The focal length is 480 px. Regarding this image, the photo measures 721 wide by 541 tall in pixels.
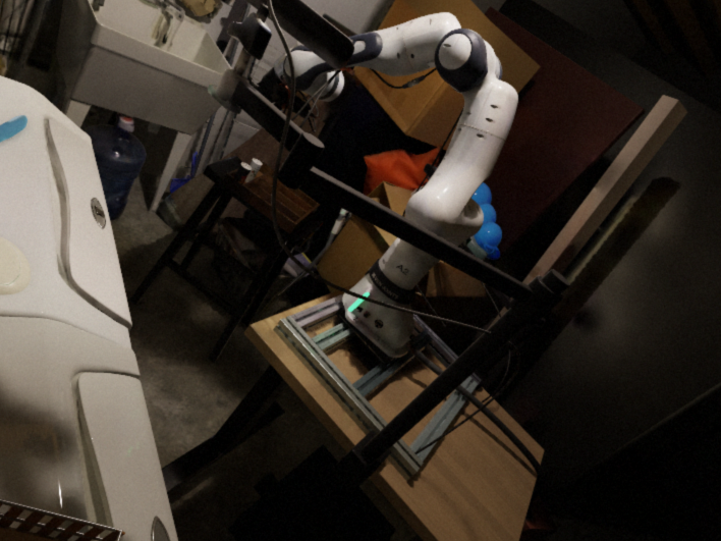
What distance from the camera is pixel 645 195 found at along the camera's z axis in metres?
2.30

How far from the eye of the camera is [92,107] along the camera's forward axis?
235.5 centimetres

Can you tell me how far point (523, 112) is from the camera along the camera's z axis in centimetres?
214.1

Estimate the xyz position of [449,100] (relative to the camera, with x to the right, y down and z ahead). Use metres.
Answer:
(0.384, -0.731, 2.104)

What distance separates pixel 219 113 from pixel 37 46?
0.89 metres

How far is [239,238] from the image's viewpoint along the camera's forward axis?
7.660ft

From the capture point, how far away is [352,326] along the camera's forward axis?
3.940ft

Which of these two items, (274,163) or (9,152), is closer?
(9,152)

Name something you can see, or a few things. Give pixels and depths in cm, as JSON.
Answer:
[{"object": "black wooden stool", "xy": [220, 190], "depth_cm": 177.6}, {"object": "large white appliance", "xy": [93, 260], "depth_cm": 84.9}]

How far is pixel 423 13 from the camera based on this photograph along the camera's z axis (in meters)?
2.25

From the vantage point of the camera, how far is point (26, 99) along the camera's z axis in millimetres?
1013

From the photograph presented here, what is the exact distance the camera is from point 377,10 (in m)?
2.76

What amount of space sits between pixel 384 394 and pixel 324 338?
0.658 feet

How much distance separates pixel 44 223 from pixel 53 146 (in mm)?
287

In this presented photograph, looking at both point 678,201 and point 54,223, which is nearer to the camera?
point 54,223

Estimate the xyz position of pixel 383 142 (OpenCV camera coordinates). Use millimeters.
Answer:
(107, -601, 2276)

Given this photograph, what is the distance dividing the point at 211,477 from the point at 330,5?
2374 millimetres

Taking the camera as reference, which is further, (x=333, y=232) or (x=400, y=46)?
(x=333, y=232)
